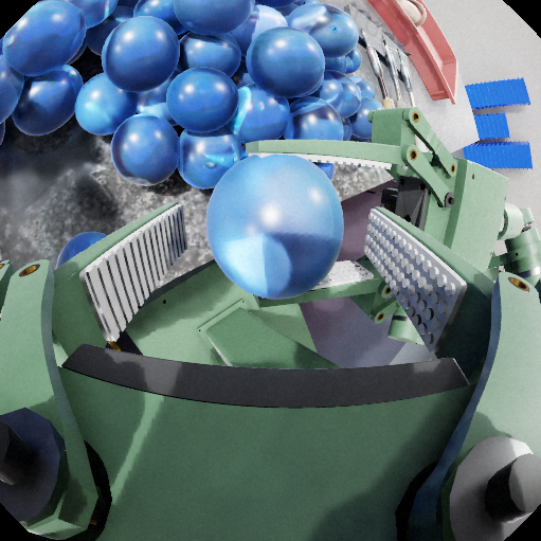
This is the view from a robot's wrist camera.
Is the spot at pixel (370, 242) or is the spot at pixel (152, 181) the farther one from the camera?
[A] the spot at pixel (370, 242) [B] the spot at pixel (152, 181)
B
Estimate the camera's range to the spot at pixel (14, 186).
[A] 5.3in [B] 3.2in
A
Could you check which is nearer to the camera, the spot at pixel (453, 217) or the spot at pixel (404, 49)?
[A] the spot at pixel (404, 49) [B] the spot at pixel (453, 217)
B
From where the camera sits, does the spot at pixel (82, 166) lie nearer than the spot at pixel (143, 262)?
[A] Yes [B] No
B
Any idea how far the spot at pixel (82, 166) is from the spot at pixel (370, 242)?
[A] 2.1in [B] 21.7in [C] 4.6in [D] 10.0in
D
